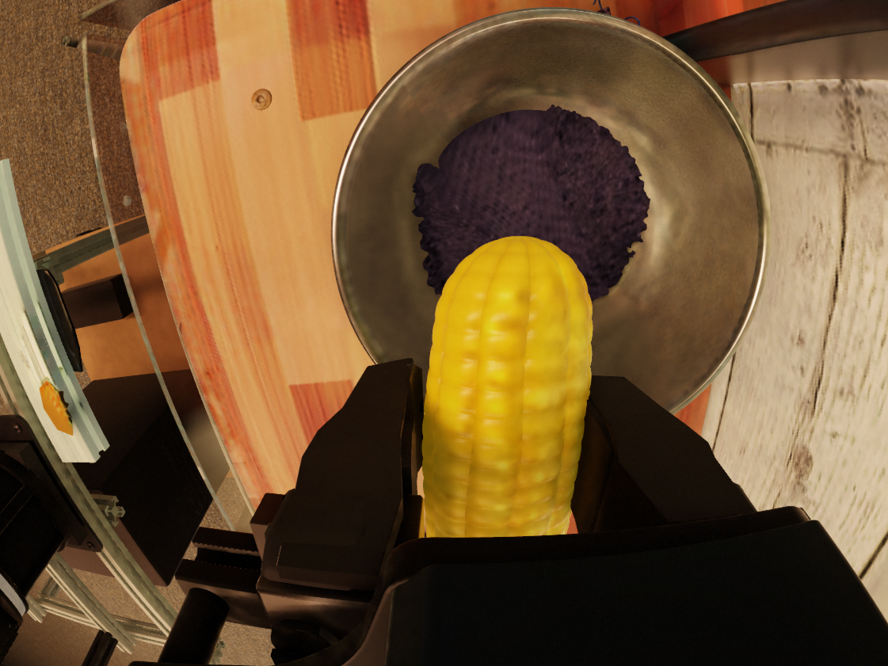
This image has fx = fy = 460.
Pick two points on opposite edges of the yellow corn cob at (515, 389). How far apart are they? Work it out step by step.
Actual size ~ 2.7 cm
Edges: (427, 382), (589, 395)
Apparent size = sqrt((589 - 427)**2 + (395 - 382)**2) = 163 px
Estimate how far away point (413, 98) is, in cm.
10.4
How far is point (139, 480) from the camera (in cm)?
41.2
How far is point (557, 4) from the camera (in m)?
0.13
